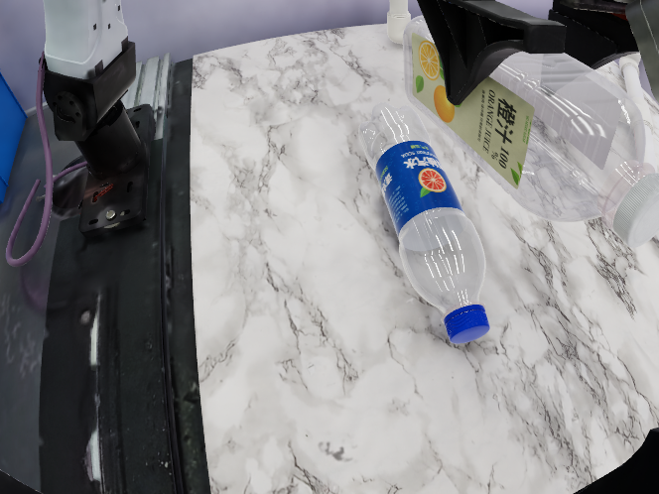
The z-distance from the camera to pixel (511, 143) is 21.3 cm.
A straight line from the large clear bottle at (575, 125) to pixel (320, 155) would be 28.7 cm long.
Looking through the camera, pixel (72, 351) is about 30.4 cm away.
In the comparison between pixel (342, 465) and the large clear bottle at (575, 125), the closer to the camera is the large clear bottle at (575, 125).
The estimated depth of pixel (320, 155) from the camera is 42.7 cm.
The estimated depth of pixel (73, 213) from the camera is 40.2 cm.
From where the picture was taken, pixel (167, 310) is about 34.5 cm away.
The depth of pixel (460, 129) is 26.1 cm.
